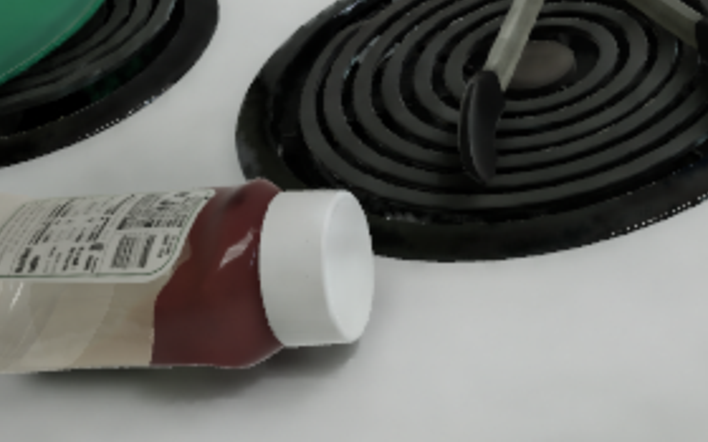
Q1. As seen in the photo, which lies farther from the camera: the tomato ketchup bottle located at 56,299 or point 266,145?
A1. It would be point 266,145.

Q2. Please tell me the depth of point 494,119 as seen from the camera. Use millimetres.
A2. Close to 719 millimeters.

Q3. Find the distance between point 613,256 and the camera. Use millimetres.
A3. About 663 millimeters.

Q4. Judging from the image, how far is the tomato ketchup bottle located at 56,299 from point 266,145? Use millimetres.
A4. Looks like 146 millimeters.

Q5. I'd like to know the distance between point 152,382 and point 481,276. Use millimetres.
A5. approx 121 millimeters

